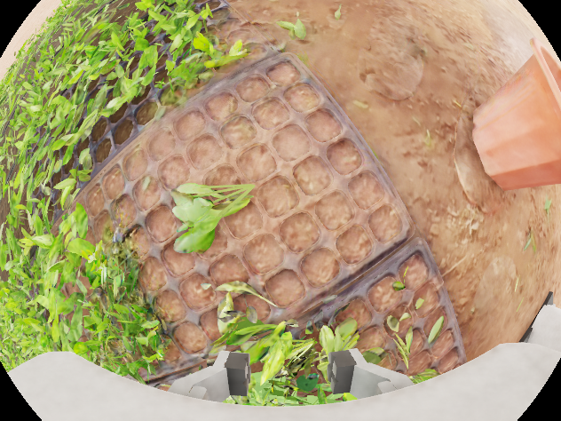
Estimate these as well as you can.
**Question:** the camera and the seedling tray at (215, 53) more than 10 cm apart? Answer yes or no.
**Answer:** yes

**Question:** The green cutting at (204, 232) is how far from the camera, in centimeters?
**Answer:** 20.5

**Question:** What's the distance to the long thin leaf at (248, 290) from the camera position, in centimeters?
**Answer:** 20.8

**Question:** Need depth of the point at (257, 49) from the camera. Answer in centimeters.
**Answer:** 24.5

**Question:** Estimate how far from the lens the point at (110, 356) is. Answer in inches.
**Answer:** 6.4

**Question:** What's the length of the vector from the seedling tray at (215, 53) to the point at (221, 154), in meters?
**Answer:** 0.128

